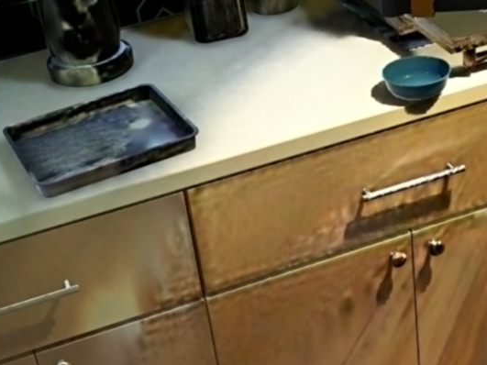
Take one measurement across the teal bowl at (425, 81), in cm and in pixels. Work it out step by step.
Physical size ≈ 11.2 cm
Edge pixels: (383, 77), (448, 77)
Size in pixels = 448 − 383 = 65 px
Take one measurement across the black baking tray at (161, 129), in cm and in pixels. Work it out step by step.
Physical size ≈ 28.0 cm
Edge pixels: (22, 164), (180, 111)
Size in pixels = √((180 − 22)² + (164 − 111)²) = 167 px
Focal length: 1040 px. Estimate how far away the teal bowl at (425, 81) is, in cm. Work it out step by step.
Depth = focal length × physical size ÷ size in pixels = 1040 × 11.2 ÷ 65 = 179.2 cm
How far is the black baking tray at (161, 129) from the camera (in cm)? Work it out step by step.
Depth = focal length × physical size ÷ size in pixels = 1040 × 28.0 ÷ 167 = 174.4 cm
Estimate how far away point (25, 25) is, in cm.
212.0
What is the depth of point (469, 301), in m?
2.008
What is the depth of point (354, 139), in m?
1.744
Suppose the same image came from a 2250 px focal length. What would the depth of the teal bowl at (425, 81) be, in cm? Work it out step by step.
Depth = focal length × physical size ÷ size in pixels = 2250 × 11.2 ÷ 65 = 387.7 cm
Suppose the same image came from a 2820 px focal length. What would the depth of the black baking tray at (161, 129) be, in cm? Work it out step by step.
Depth = focal length × physical size ÷ size in pixels = 2820 × 28.0 ÷ 167 = 472.8 cm
